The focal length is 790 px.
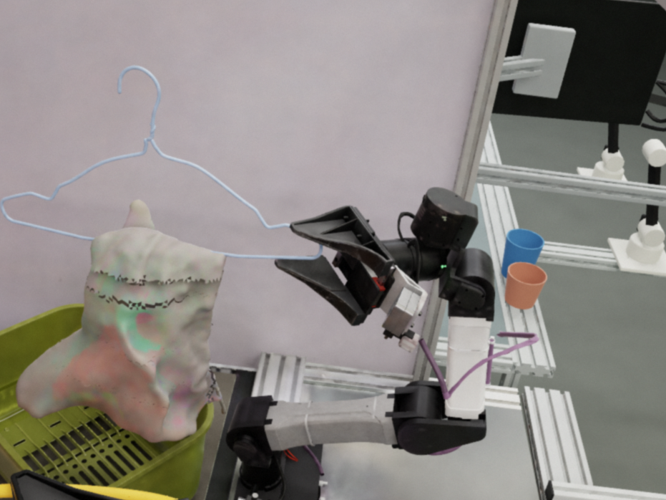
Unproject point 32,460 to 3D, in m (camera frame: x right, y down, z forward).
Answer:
(-0.487, 0.340, 1.276)

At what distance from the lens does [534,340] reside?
3.001 ft

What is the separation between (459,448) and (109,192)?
0.764m

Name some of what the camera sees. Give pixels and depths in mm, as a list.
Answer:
- blue hanger [75, 178]: 926 mm
- grey garment [169, 379]: 1016 mm
- yellow hanger [3, 490]: 529 mm

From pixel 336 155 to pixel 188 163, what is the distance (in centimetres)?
45.1

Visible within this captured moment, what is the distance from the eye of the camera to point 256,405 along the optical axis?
1208 millimetres

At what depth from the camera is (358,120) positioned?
127.6 cm

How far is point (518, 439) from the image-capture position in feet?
4.712

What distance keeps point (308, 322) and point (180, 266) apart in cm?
59.2

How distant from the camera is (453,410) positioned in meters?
1.102

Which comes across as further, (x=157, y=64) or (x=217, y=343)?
(x=217, y=343)

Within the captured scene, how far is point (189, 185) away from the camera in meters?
1.361

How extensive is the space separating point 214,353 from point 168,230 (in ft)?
0.951

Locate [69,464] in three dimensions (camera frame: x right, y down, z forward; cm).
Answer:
(-42.3, 34.4, 126.6)

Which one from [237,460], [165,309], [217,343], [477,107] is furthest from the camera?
[217,343]

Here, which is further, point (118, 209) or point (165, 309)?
point (118, 209)

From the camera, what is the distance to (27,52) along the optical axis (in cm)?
125.0

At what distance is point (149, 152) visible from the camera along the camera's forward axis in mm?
1331
